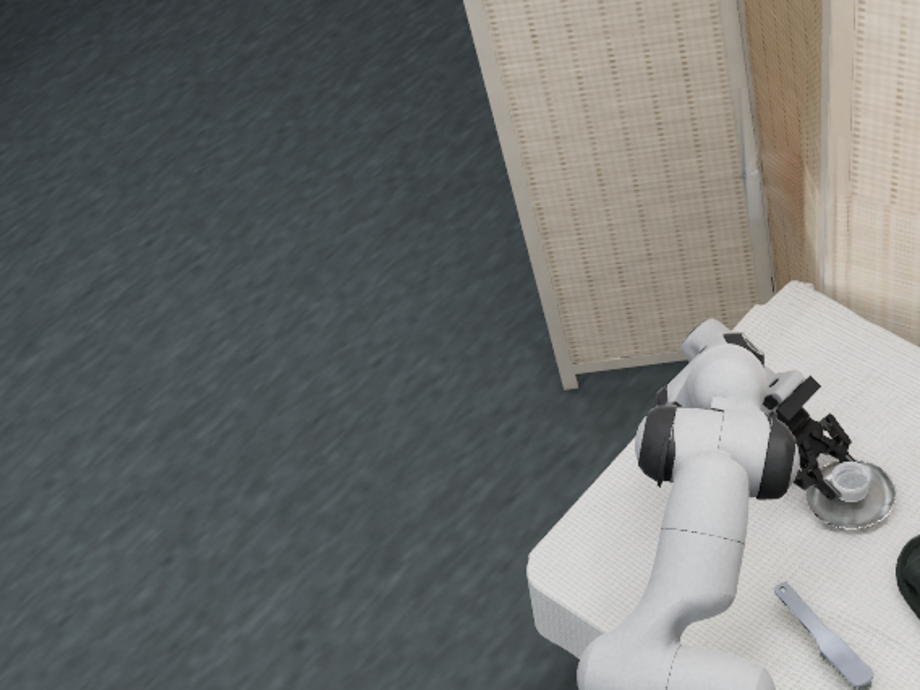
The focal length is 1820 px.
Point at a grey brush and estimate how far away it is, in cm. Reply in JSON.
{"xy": [859, 671], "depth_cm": 265.9}
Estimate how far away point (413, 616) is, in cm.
377.1
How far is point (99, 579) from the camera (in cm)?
395.0
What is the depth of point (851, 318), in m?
3.183
